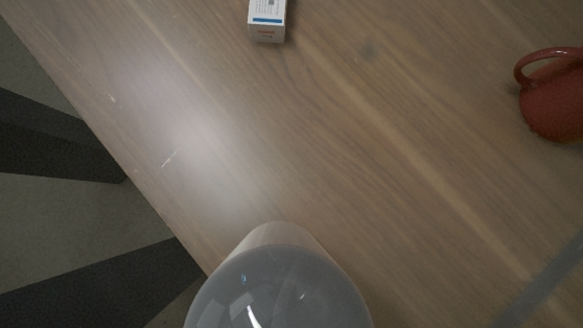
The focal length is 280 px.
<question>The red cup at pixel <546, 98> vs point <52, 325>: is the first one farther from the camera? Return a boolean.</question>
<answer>false</answer>
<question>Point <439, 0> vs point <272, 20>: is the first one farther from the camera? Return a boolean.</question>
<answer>true</answer>
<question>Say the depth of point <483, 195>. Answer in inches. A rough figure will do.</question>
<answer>11 inches</answer>
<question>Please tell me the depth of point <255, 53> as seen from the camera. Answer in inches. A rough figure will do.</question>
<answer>11 inches</answer>
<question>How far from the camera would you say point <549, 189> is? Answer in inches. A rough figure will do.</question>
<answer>11 inches</answer>
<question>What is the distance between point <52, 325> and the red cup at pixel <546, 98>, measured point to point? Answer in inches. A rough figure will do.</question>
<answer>23 inches</answer>
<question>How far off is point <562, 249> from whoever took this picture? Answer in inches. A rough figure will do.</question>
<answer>10 inches</answer>
